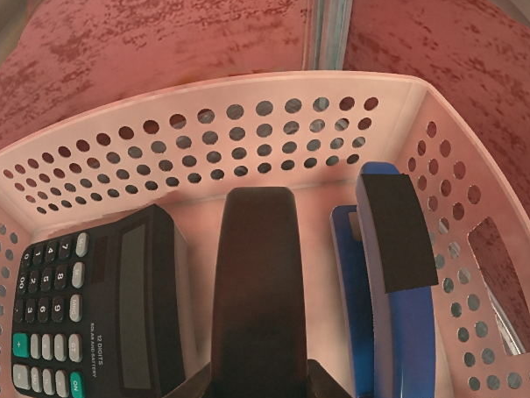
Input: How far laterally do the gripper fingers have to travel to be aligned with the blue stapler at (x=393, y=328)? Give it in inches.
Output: 2.1 inches right
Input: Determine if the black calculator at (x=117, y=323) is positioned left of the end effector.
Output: Yes
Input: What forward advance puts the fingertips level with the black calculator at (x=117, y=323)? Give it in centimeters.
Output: 3.2 centimeters
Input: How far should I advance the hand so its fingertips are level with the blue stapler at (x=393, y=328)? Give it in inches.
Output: 0.5 inches
